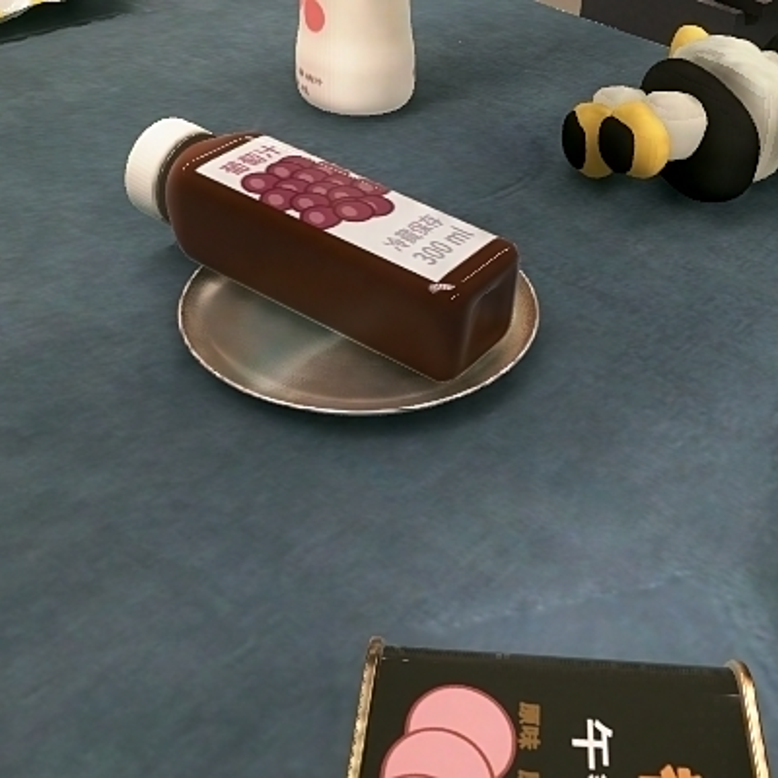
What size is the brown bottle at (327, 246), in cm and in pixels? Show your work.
Actual span ≈ 15.0 cm
Edge pixels: (159, 171), (509, 327)
Span in the image = √((509 - 159)² + (327 - 171)²) = 383 px
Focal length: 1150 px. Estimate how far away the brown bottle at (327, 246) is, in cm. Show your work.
Distance = focal length × actual span / span in the image = 1150 × 15.0 / 383 = 45.0 cm
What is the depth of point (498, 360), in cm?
44.7
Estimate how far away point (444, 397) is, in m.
0.425
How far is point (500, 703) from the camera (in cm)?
25.9
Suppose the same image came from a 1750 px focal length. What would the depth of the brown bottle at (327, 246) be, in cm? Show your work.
Distance = focal length × actual span / span in the image = 1750 × 15.0 / 383 = 68.5 cm
